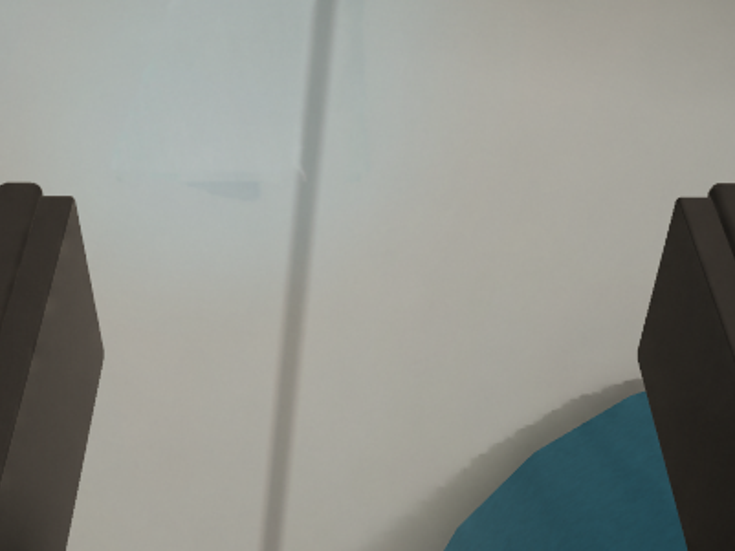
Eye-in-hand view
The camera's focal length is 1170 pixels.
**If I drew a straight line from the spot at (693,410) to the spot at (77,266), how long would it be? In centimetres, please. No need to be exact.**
6

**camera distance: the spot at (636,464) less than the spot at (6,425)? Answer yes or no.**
no

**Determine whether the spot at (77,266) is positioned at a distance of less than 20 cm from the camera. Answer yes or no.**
yes

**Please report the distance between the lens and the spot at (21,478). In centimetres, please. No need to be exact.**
9

